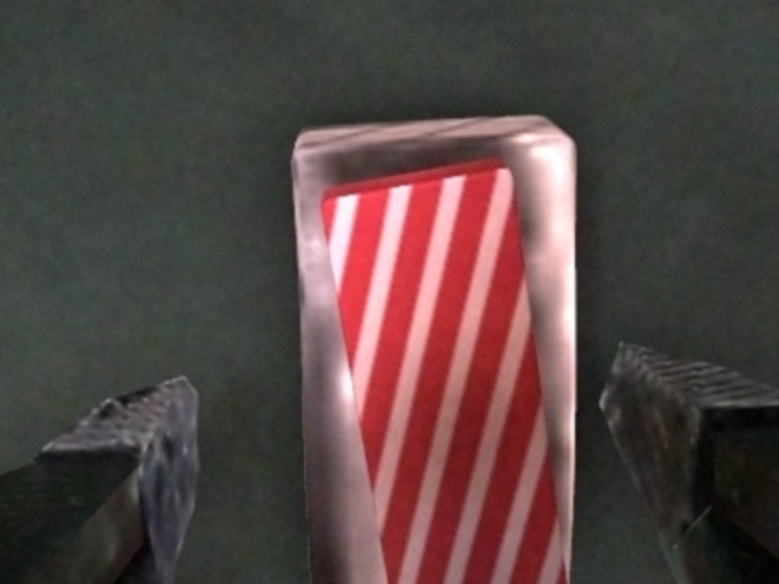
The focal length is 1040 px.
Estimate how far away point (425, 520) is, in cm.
13.9
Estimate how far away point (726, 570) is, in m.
0.119
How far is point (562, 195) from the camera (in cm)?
13.4
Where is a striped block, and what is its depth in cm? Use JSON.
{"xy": [490, 277], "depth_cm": 12.9}
